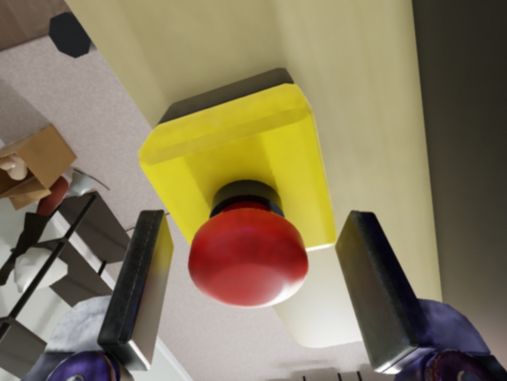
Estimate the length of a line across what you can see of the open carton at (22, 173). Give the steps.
Actual span ≈ 29.0 cm
Opposite edges: (6, 144), (37, 200)
Apparent span = √((37 - 6)² + (200 - 144)²) = 64 px
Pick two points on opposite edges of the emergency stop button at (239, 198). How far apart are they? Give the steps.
Actual span ≈ 6.5 cm
Opposite edges: (174, 220), (325, 169)
Apparent span = √((325 - 174)² + (220 - 169)²) = 159 px
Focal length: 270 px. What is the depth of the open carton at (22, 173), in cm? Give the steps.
Depth = focal length × actual span / apparent span = 270 × 29.0 / 64 = 122.3 cm
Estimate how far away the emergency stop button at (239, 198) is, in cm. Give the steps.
Depth = focal length × actual span / apparent span = 270 × 6.5 / 159 = 11.0 cm
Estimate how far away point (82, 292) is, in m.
1.468
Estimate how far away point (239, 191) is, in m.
0.095
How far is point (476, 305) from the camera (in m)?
0.167
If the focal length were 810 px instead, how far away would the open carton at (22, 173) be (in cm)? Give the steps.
Depth = focal length × actual span / apparent span = 810 × 29.0 / 64 = 367.0 cm
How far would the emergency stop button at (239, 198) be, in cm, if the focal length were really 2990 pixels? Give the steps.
Depth = focal length × actual span / apparent span = 2990 × 6.5 / 159 = 122.2 cm
